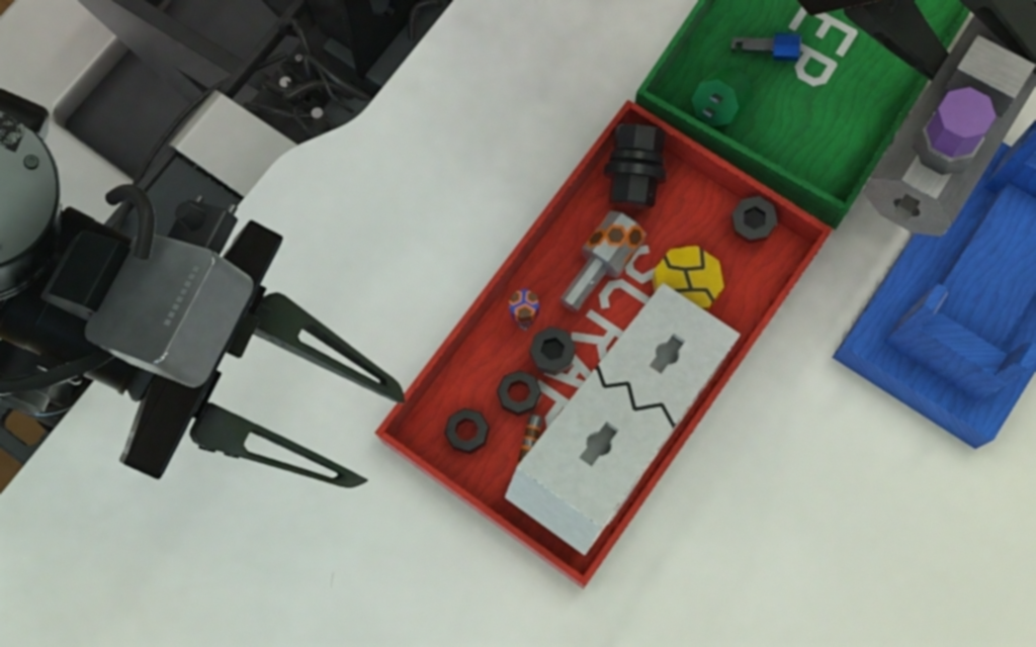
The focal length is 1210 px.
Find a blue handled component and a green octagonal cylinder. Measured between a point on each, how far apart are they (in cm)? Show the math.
Blue handled component: pixel (791, 53), depth ≈ 74.3 cm
Green octagonal cylinder: pixel (731, 93), depth ≈ 71.4 cm
Gap across the image ≈ 5.2 cm
Depth gap = 74.3 − 71.4 = 2.9 cm
Straight-line distance = √(gap across the image² + depth gap²) = √(5.2² + 2.9²) = 6.0 cm
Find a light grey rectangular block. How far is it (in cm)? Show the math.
Location: (629, 430)
Opposite edges: (542, 524), (699, 307)
Apparent span = √((699 − 542)² + (524 − 307)²) = 268 px
Real span ≈ 15.2 cm
Distance = focal length × real span ÷ apparent span = 1210 × 15.2 ÷ 268 = 68.6 cm
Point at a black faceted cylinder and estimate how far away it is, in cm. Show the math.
Location: (636, 173)
Opposite edges: (635, 124), (635, 209)
Apparent span = 209 − 124 = 85 px
Real span ≈ 5.0 cm
Distance = focal length × real span ÷ apparent span = 1210 × 5.0 ÷ 85 = 71.2 cm
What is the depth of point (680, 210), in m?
0.733
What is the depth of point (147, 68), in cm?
138.6
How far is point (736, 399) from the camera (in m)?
0.706
